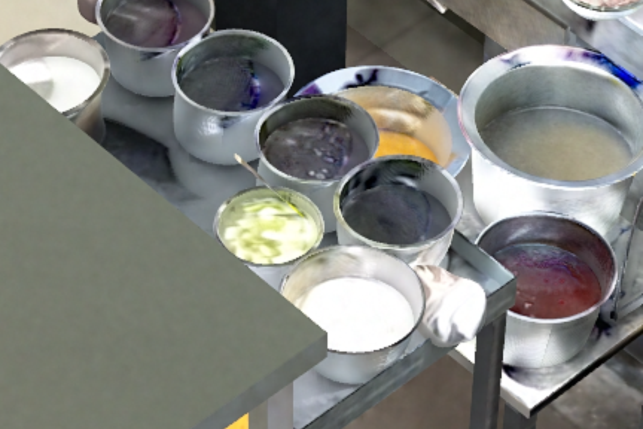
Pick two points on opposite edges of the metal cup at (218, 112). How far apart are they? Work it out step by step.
Physical size ≈ 18.7 cm
Edge pixels: (203, 160), (247, 29)
Size in pixels = √((247 - 203)² + (160 - 29)²) = 138 px
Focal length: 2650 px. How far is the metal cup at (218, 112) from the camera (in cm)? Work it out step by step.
Depth = focal length × physical size / size in pixels = 2650 × 18.7 / 138 = 359.1 cm
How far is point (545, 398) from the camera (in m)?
3.617
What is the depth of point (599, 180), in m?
3.646
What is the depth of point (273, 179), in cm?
340.2
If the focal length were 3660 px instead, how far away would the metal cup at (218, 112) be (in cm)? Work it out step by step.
Depth = focal length × physical size / size in pixels = 3660 × 18.7 / 138 = 496.0 cm
